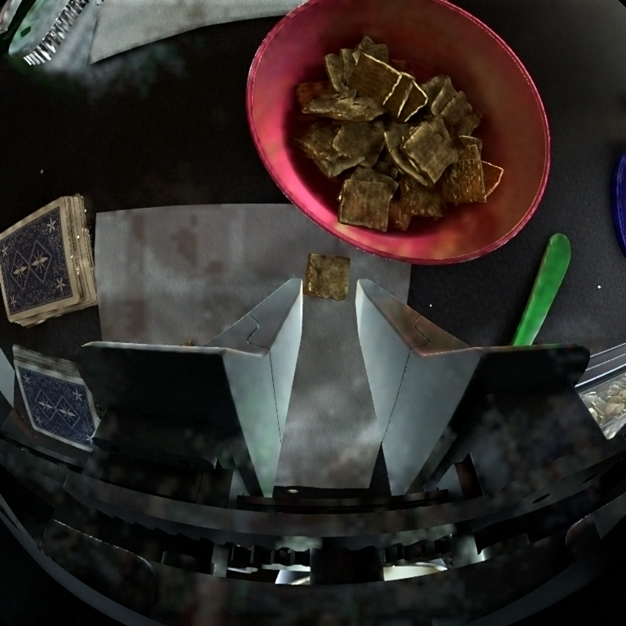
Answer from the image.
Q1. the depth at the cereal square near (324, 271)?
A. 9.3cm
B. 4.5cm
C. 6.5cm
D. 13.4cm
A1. D.

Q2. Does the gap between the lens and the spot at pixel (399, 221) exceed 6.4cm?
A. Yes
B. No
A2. A.

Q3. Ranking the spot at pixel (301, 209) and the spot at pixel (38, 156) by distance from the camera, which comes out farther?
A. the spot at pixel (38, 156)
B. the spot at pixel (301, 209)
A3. A.

